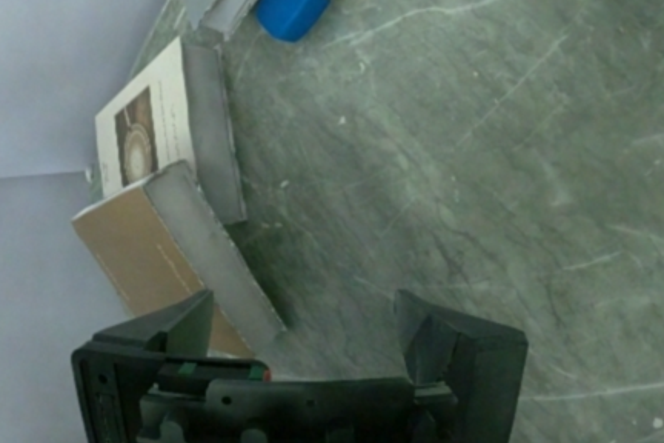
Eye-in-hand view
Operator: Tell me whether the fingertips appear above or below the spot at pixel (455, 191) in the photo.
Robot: In the photo, the fingertips are below the spot at pixel (455, 191).
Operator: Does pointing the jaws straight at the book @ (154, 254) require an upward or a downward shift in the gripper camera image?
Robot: Nudge it up.
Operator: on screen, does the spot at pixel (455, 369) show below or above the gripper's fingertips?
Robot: In the image, the spot at pixel (455, 369) is below the gripper's fingertips.
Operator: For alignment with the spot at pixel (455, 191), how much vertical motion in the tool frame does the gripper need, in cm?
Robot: Offset is 6.2 cm up.
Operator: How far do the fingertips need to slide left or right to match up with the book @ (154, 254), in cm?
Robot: I'd say 10.8 cm to the left.
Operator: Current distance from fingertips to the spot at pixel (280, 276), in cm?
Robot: Looks like 11.3 cm.
